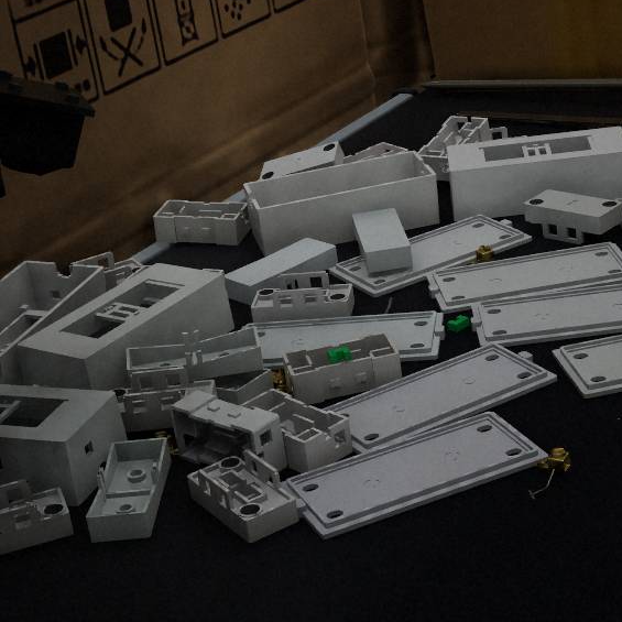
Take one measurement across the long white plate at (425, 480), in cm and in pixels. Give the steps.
Actual span ≈ 7.7 cm
Opposite edges: (297, 512), (523, 434)
Span in the image = √((523 - 297)² + (512 - 434)²) = 239 px
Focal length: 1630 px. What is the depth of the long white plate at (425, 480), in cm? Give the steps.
Distance = focal length · actual span / span in the image = 1630 · 7.7 / 239 = 52.5 cm
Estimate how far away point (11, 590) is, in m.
0.47
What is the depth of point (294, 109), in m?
0.81
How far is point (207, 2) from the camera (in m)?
0.74
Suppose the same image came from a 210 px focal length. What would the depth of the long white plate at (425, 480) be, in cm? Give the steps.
Distance = focal length · actual span / span in the image = 210 · 7.7 / 239 = 6.8 cm
